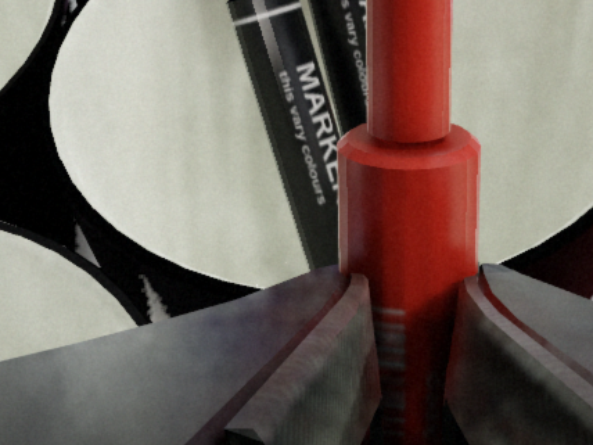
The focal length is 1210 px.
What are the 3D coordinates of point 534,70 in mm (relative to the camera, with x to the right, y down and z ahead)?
(43, -28, 217)

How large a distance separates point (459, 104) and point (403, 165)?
0.514ft

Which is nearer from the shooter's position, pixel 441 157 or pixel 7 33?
pixel 441 157

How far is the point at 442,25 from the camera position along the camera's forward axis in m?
0.08

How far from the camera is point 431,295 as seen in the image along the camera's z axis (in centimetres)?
8.6

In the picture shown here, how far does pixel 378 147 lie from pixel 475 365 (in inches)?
0.82

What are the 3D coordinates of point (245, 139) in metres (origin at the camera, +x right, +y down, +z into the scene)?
(-0.010, -0.016, 0.239)

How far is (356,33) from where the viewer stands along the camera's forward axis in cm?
20.6

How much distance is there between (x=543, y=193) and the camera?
0.756ft

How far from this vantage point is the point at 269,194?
0.25 metres

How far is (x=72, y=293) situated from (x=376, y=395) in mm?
87

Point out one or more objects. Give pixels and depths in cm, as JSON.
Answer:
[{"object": "marker", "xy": [306, 103], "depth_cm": 20.1}]

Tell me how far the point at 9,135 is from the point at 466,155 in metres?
0.12

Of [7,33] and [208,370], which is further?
[7,33]

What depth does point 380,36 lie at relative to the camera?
82mm

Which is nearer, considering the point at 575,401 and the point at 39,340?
the point at 575,401

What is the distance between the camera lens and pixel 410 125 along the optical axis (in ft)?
0.27

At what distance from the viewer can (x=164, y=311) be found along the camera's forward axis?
0.17 meters
